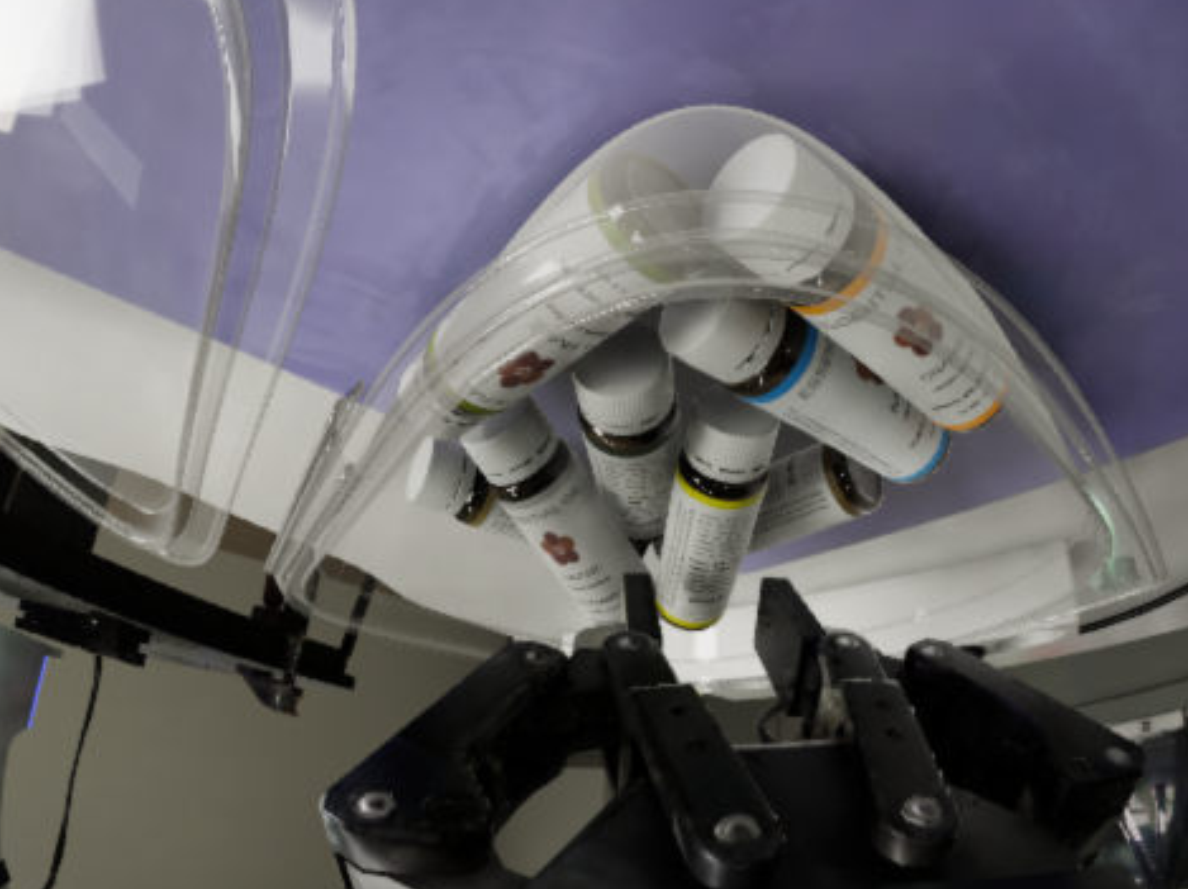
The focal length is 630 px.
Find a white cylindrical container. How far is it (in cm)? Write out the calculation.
Position in the image: (695, 525)
Opposite edges: (663, 536), (747, 551)
Size in the image = √((747 − 663)² + (551 − 536)²) = 85 px
Actual size ≈ 2.3 cm
Distance from the camera = focal length × actual size ÷ size in the image = 630 × 2.3 ÷ 85 = 17.0 cm
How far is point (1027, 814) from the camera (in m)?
0.082
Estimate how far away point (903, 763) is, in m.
0.079
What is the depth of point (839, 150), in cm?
9.4
